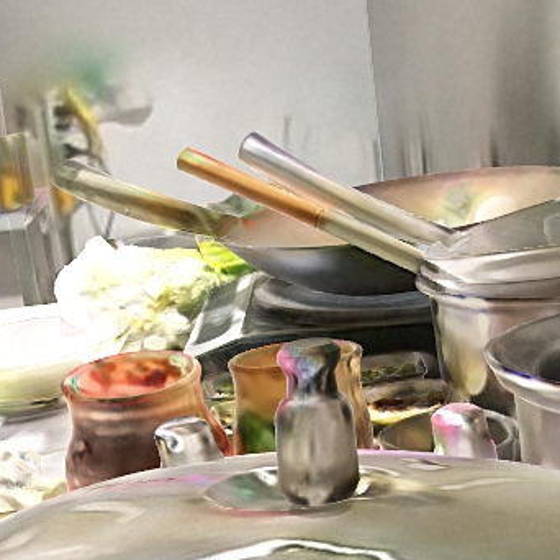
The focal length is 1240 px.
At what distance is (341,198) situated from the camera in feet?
3.717

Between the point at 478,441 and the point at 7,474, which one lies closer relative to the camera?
the point at 478,441

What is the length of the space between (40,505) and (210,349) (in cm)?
80.6

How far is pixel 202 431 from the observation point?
406 millimetres

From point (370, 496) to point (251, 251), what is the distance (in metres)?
0.908

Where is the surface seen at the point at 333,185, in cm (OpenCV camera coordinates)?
(4.8, -8.4, 114.2)

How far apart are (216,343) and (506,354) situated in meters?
0.432

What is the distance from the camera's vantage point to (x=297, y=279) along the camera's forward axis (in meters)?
1.250

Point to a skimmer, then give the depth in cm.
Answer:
[290, 207], 108.9 cm

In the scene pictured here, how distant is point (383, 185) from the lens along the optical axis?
1.518 metres

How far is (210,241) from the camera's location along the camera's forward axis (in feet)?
5.270

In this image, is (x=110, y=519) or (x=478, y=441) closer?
(x=110, y=519)

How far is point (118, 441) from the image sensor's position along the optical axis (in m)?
0.732

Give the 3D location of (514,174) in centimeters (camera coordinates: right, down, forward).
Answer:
(26.9, -12.0, 143.9)

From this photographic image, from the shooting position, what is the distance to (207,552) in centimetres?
29.7

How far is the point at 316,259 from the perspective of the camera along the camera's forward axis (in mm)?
1192

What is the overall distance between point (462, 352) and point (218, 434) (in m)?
0.305

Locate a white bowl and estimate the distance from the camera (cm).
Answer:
(51,351), 145.2 cm
